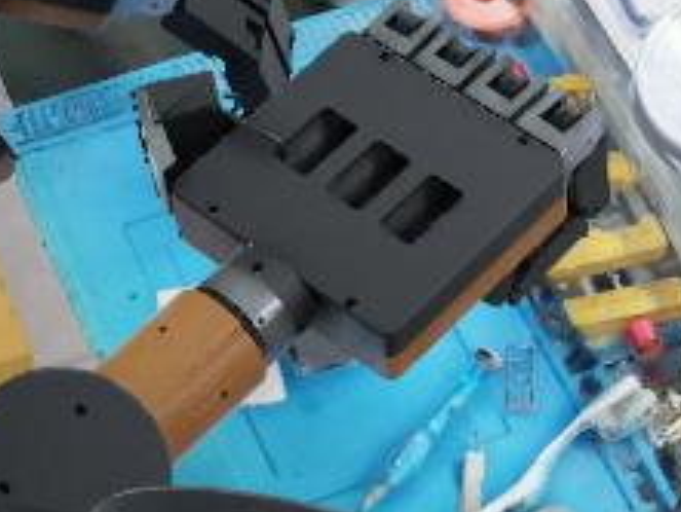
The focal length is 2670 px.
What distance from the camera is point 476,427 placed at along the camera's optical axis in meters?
1.336

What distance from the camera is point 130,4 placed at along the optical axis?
4.152 ft

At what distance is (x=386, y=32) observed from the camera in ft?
3.861

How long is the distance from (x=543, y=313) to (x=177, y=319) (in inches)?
13.37

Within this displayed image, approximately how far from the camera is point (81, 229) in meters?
1.387

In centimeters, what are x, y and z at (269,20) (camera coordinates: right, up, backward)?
(-3.5, 11.7, -132.2)

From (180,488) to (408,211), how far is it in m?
0.442

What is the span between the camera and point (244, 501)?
0.688m

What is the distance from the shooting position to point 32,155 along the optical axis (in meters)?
1.411

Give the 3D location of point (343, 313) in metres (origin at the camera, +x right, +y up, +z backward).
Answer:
(0.001, -0.023, -1.091)

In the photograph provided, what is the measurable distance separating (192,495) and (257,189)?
44.4 cm

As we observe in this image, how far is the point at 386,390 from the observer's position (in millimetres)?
1345

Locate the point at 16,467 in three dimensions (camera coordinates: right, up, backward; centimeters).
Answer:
(-11.3, -7.4, -92.9)

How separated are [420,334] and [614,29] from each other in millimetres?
316

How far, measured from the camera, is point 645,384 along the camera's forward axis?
135.5 cm

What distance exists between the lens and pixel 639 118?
1.314 meters
